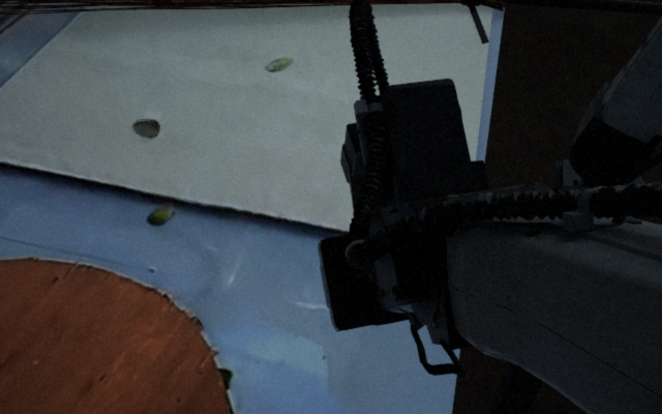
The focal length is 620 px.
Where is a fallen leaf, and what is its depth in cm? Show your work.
Pixel: (159, 216)
Endpoints: (150, 225), (172, 203)
Apparent size = √((172 − 150)² + (225 − 203)²) = 31 px
Real size ≈ 3.7 cm
Distance = focal length × real size / apparent size = 620 × 3.7 / 31 = 74.0 cm
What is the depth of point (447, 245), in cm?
24.7
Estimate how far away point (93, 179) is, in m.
0.730
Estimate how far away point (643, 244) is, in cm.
16.9
